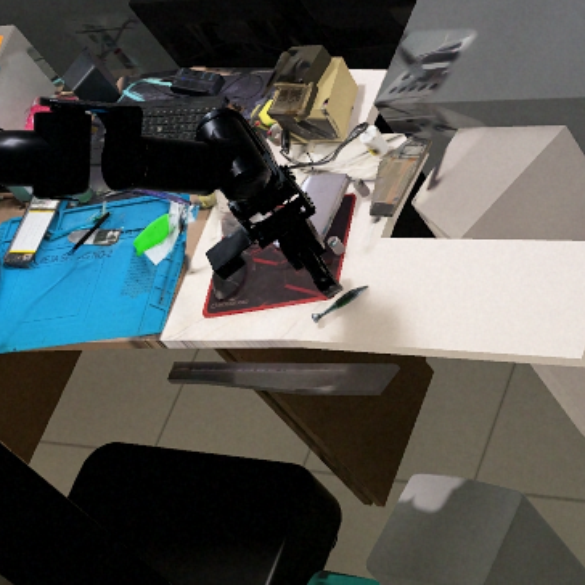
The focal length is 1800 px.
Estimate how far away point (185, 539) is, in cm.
339.2
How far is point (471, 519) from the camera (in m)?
2.70
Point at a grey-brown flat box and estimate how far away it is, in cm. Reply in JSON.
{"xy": [404, 158], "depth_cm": 291.2}
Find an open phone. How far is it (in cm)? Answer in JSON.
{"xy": [31, 229], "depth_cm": 326.9}
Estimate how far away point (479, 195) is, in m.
2.81
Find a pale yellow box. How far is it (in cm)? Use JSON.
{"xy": [299, 74], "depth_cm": 298.3}
